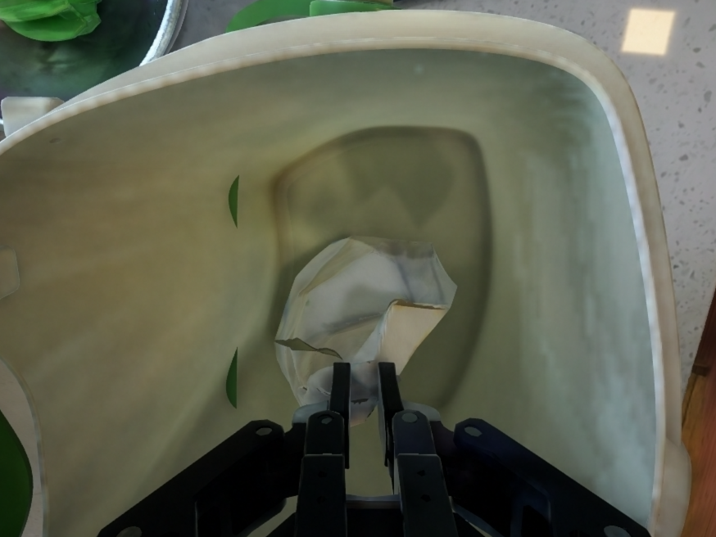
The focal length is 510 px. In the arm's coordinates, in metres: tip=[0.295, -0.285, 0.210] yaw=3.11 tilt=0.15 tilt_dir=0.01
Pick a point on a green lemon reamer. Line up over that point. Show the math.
Green lemon reamer: pixel (49, 6)
Going straight down, the gripper lands at: (390, 273)
Error right in the image ≈ -0.198 m
Error up in the image ≈ 0.168 m
Image right, in the arm's axes = (cos(yaw), sin(yaw)) = (cos(3.11), sin(3.11)) = (-1.000, 0.032)
Image up, in the arm's axes = (-sin(yaw), cos(yaw)) = (-0.032, -1.000)
Move = error right * image right + error up * image up = -0.198 * (-1.000, 0.032) + 0.168 * (-0.032, -1.000) = (0.193, -0.174) m
Goal = tip + move = (0.295, -0.285) + (0.193, -0.174) = (0.488, -0.459) m
Length of the move = sqrt(0.193^2 + (-0.174)^2) = 0.260 m
Lined up to begin with (within 0.02 m)? 0.260 >= 0.02, so no
